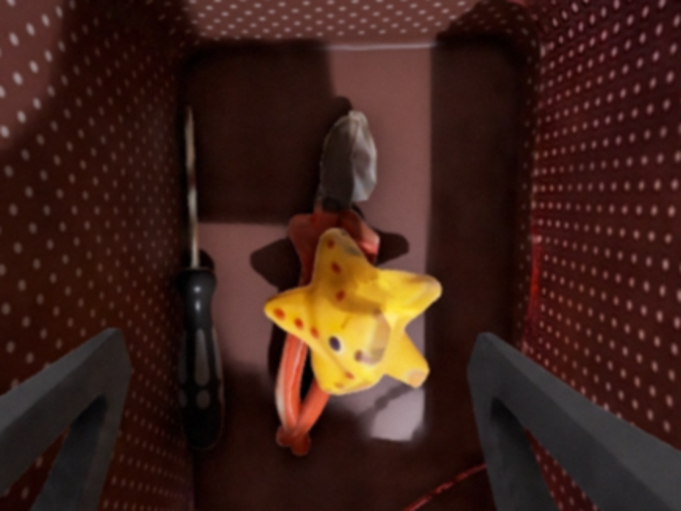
- I'd like the distance from the camera to the black handled screwdriver @ 196,407. Answer in m.
- 0.204 m
- I'd like the distance from the camera to the yellow starfish toy @ 358,316. Answer in m.
- 0.172 m
- I'd like the distance from the camera to point 117,468. Answer in m.
- 0.152 m
- I'd like the distance from the camera to point 569,125. Answer in m.
- 0.178 m
- I'd like the distance from the camera to point 513,138. Answer in m.
- 0.218 m
